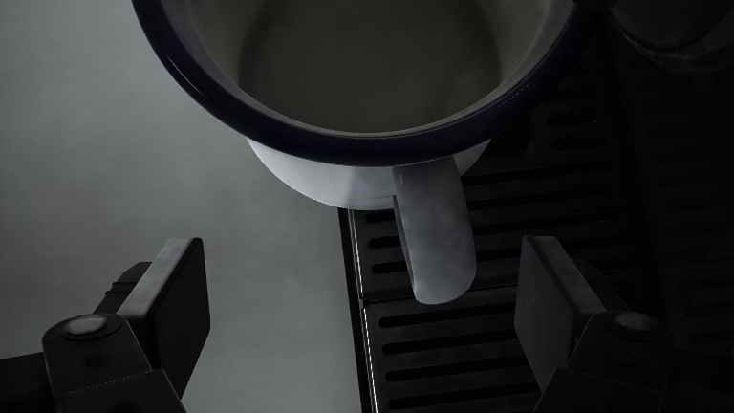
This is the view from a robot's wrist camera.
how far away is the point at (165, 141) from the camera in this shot 29.0cm
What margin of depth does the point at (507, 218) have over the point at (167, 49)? 7.7cm
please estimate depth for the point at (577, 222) 21.7cm
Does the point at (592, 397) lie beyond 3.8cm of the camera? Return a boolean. true
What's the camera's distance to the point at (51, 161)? 28.9cm
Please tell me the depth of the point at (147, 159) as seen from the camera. 28.9cm
